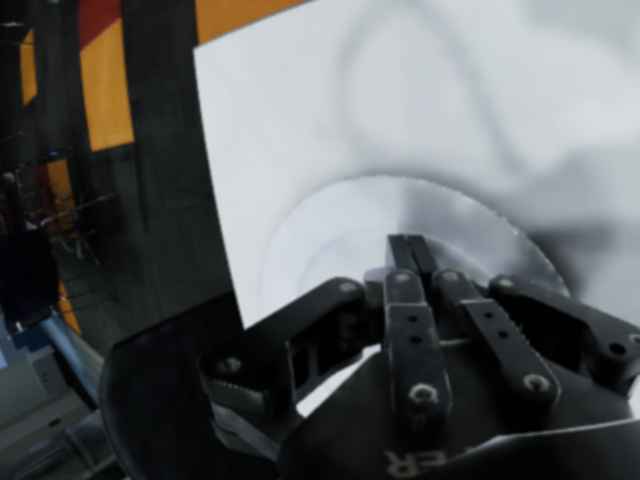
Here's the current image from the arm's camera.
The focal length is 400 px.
Input: Guess how far the spot at (157, 341) is from the lens.
Output: About 44.9 centimetres.
Input: left or right for the spot at (197, 60)
Output: Left.
Input: How do I reposition the tool tip sideways and up or down so it's aimed at the spot at (228, 76)?
Output: Left: 9.2 centimetres / up: 7.8 centimetres.
Input: how far left or right do the fingers have to go to be in line with the spot at (157, 341)
Output: Left: 25.5 centimetres.
Input: Checking: how far is the spot at (228, 76) from my camera right now?
Output: About 21.9 centimetres.
